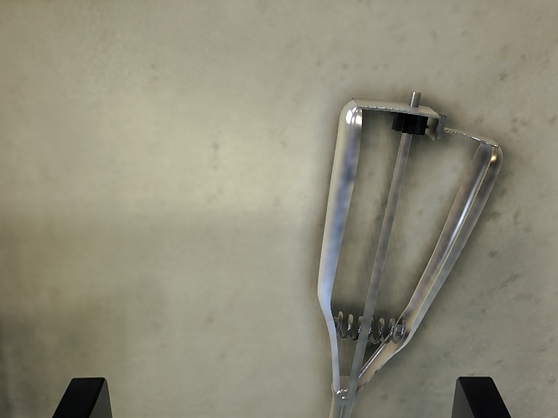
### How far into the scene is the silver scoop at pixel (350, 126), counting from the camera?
8.5 inches.

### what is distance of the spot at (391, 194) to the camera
9.1 inches.

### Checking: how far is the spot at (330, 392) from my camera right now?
11.0 inches.

